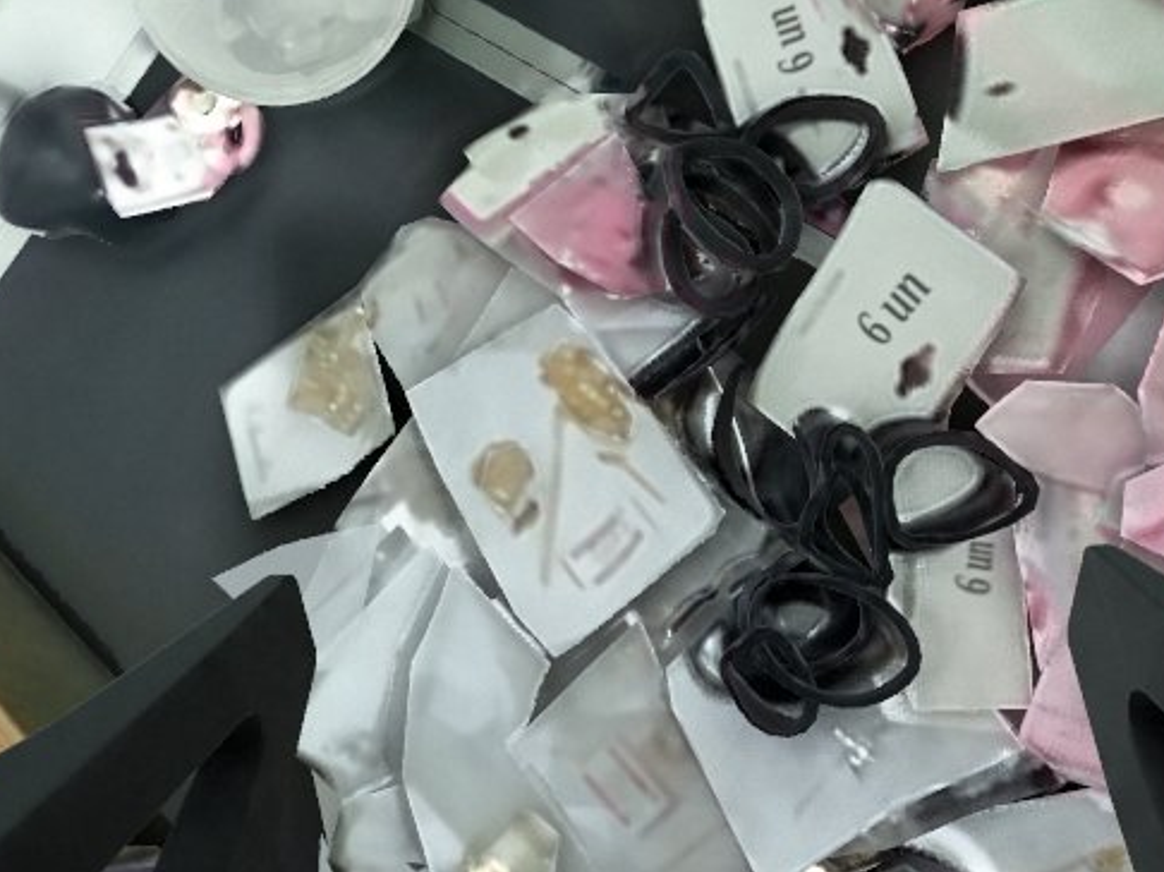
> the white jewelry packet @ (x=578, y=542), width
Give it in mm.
56 mm
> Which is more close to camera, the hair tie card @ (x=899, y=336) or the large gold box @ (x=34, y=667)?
the hair tie card
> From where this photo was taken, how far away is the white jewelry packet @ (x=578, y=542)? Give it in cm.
24.4 cm
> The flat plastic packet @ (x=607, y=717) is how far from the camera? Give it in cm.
23.1 cm
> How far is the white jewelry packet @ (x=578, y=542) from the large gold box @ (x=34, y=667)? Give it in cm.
17.8 cm
